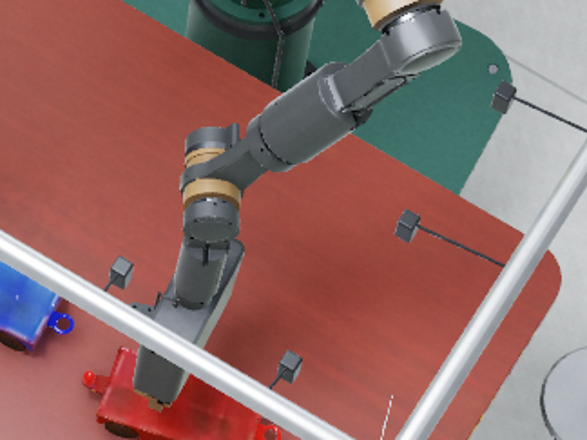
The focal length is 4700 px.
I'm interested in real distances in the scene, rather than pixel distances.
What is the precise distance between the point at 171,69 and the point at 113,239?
0.191 metres

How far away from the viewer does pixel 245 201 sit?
4.594m

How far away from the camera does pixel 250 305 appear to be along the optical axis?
455.3cm

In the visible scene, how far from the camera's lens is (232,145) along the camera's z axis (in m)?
4.187

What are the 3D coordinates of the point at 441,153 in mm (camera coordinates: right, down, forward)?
(162, -74, 5164)

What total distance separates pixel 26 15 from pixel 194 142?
477 millimetres

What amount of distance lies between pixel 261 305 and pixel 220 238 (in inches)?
13.90

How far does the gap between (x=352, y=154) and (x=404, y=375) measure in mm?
236

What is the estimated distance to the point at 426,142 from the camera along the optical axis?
5.167 meters

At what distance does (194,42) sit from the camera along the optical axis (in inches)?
190.85

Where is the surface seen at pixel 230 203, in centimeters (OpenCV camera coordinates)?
(-5.6, -1.5, 420.3)

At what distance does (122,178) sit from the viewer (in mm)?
4593

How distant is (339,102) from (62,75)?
62.2 centimetres

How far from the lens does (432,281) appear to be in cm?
457.8

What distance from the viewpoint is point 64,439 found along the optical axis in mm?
4486

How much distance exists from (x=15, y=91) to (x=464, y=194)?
0.936 metres

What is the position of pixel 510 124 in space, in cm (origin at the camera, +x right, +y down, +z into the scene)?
(25.2, -11.2, 546.0)

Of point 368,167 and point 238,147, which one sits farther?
point 368,167

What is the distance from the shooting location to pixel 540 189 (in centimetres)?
543.2
